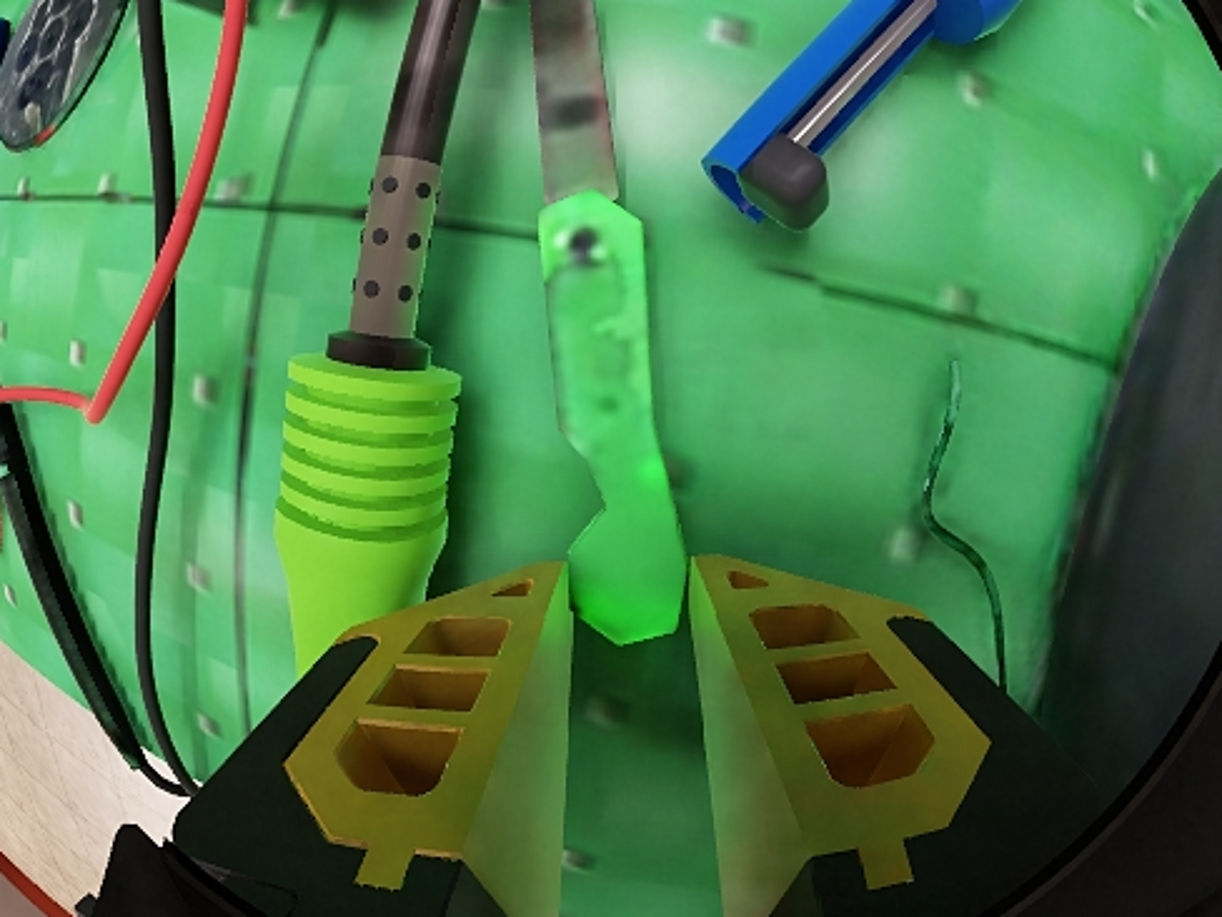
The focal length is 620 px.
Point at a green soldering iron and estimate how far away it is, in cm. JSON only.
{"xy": [369, 459], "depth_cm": 7.6}
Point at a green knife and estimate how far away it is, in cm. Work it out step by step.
Position in the image: (612, 369)
Edges: (546, 308), (647, 300)
Apparent span = √((647 − 546)² + (308 − 300)²) = 101 px
True span ≈ 1.5 cm
Distance = focal length × true span ÷ apparent span = 620 × 1.5 ÷ 101 = 9.2 cm
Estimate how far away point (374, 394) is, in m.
0.07
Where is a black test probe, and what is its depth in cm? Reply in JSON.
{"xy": [18, 504], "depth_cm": 10.8}
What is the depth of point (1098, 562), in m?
0.08
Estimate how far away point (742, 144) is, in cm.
7.5
